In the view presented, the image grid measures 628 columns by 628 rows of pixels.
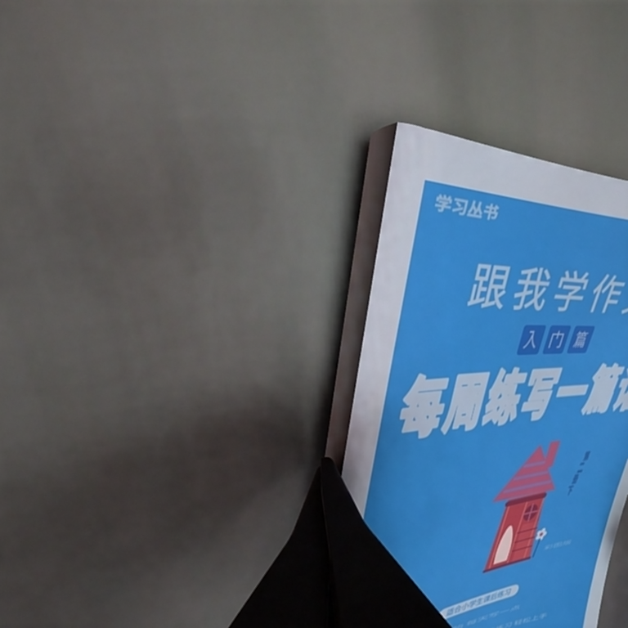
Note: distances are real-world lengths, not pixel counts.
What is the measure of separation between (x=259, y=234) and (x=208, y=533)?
0.096m

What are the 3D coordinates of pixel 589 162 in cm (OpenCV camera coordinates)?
(10.3, -5.7, 13.2)

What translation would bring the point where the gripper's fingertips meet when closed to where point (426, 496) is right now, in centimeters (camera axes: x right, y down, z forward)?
(3.5, 1.3, 1.3)

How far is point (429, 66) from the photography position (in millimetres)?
99

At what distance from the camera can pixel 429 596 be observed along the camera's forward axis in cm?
13.6

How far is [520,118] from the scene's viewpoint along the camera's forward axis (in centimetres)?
11.5

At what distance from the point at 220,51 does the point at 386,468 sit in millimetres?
119

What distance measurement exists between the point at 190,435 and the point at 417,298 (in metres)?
0.075

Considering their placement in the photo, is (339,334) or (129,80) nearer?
(129,80)

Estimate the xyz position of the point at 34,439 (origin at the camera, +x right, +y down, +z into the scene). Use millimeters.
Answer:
(-69, 31, 87)

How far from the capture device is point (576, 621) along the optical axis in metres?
0.174

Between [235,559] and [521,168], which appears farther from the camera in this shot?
[235,559]

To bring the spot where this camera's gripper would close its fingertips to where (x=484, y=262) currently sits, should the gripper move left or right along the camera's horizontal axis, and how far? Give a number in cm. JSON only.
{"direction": "right", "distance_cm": 4.6}

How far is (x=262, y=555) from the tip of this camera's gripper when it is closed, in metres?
0.045

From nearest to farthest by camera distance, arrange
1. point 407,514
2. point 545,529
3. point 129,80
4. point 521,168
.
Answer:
point 129,80 < point 521,168 < point 407,514 < point 545,529

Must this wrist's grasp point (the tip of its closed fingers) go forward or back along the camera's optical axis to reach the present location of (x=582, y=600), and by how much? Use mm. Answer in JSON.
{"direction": "forward", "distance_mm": 66}

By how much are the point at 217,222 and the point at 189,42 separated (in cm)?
3.8

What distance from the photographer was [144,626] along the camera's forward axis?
0.113 m

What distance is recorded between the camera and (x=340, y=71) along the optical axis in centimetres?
9.1

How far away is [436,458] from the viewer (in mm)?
116

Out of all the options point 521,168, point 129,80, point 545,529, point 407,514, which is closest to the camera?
point 129,80

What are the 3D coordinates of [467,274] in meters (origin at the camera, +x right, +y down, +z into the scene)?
(0.044, -0.011, 0.100)

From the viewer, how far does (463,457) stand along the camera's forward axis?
0.399 feet

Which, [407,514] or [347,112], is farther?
[407,514]

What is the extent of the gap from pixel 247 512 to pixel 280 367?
5.2 centimetres

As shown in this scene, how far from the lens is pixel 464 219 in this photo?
0.094 meters

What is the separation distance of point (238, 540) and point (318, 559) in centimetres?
6.8
